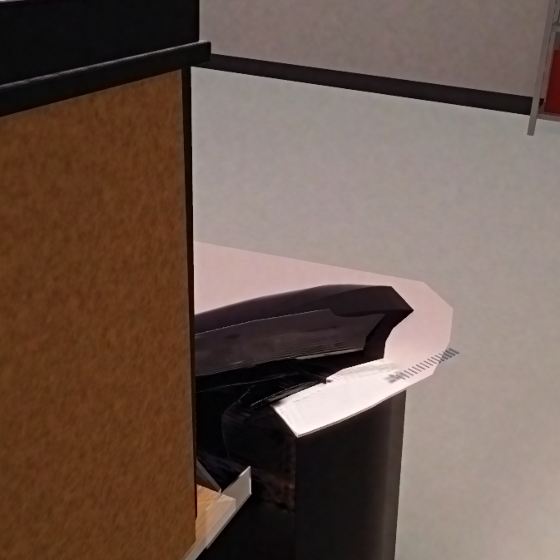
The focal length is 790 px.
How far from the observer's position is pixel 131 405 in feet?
1.551

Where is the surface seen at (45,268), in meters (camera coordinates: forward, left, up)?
(0.374, 0.110, 0.006)

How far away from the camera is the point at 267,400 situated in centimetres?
83.3

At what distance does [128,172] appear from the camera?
0.415 metres

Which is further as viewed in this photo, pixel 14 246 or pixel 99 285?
pixel 99 285

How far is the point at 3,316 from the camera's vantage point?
35.7 cm

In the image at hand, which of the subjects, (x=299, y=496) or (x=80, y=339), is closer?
(x=80, y=339)

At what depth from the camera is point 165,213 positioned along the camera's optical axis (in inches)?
17.97

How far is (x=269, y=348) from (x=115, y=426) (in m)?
0.421

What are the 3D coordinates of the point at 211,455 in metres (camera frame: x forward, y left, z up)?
(0.821, 0.070, -0.180)

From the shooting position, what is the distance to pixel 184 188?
1.538 ft

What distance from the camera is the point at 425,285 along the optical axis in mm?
1123

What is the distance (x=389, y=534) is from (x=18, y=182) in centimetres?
98.0

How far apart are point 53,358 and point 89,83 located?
0.136 metres

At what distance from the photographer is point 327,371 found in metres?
0.894

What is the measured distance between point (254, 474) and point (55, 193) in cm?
53.5

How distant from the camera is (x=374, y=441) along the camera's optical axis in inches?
38.72

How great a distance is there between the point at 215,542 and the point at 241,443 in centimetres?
15.4

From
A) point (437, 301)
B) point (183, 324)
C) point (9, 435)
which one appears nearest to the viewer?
point (9, 435)

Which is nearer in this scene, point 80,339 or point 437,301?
point 80,339

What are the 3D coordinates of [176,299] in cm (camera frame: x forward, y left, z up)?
(49.2, 6.4, -1.2)

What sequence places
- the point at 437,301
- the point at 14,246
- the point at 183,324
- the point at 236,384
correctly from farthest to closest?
the point at 437,301 > the point at 236,384 > the point at 183,324 > the point at 14,246

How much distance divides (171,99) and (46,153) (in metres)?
0.101
